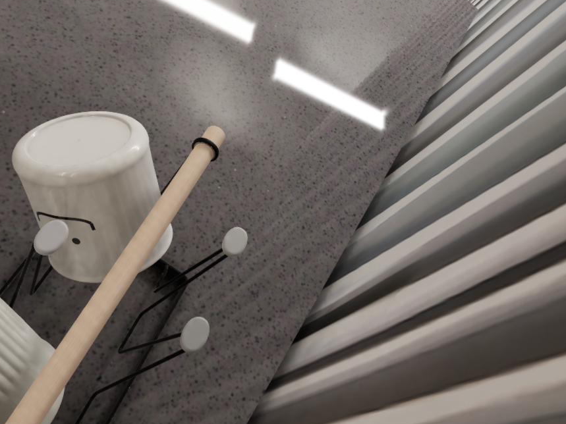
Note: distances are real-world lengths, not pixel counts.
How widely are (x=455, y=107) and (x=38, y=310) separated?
0.571 m

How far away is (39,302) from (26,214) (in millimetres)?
78

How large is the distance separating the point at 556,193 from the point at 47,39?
0.485 meters

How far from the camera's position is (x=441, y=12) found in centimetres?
102.1

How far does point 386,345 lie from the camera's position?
0.451 m

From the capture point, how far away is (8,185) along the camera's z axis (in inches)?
19.93

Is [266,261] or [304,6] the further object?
[304,6]

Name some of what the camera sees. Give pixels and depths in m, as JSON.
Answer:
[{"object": "black wire cup rack", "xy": [30, 418], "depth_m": 0.279}]

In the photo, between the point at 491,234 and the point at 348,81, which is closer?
the point at 491,234

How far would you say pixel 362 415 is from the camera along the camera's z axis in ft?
1.331

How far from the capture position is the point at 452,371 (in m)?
0.354

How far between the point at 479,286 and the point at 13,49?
0.469 metres

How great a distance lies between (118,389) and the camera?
1.577 ft

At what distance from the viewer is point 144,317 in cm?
51.8

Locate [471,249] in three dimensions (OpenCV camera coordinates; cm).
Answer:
(13.9, 2.8, 45.0)

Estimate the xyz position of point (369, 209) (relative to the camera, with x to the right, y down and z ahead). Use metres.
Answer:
(0.111, -0.003, 0.781)

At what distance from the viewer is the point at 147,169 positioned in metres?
0.406

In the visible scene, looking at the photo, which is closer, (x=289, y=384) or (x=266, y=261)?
(x=289, y=384)
